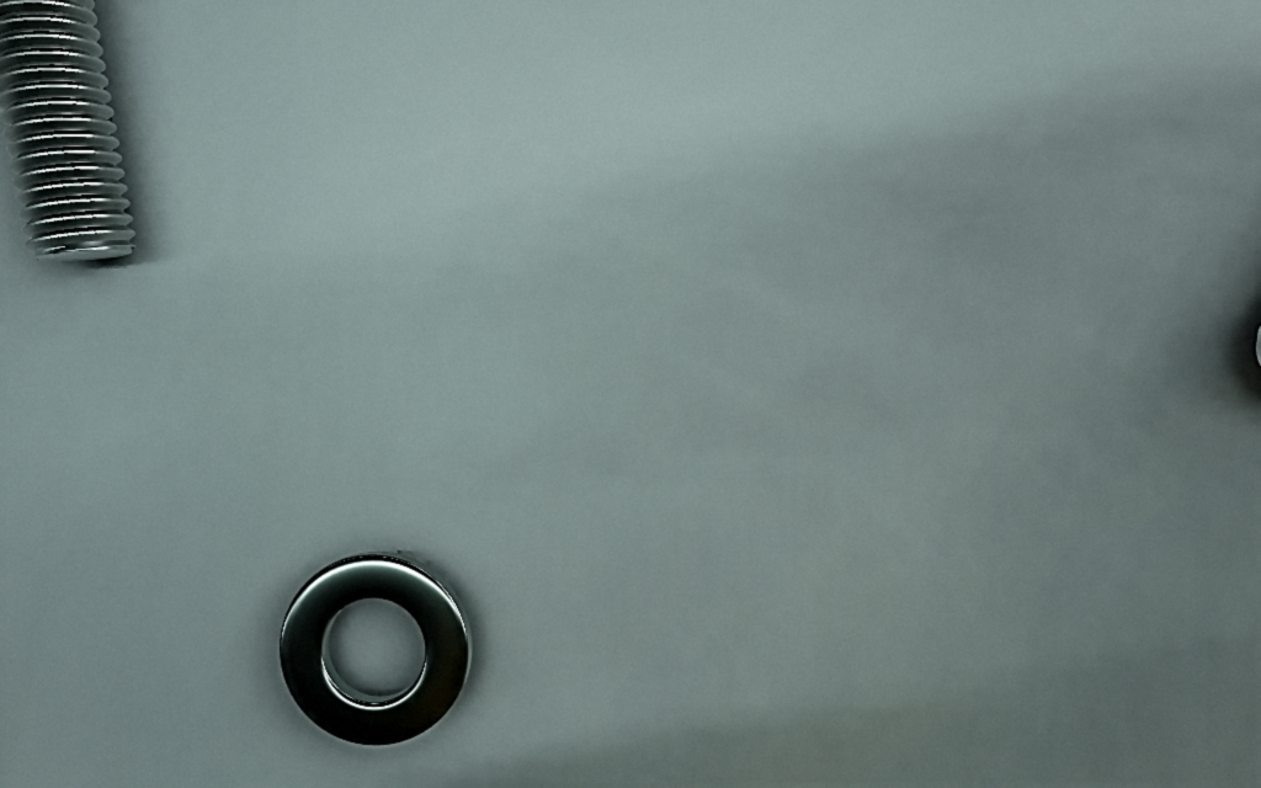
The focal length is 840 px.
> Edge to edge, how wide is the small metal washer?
0.020 meters
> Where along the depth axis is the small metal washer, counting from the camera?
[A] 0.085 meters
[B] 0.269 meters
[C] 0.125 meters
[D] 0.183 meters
[A] 0.085 meters
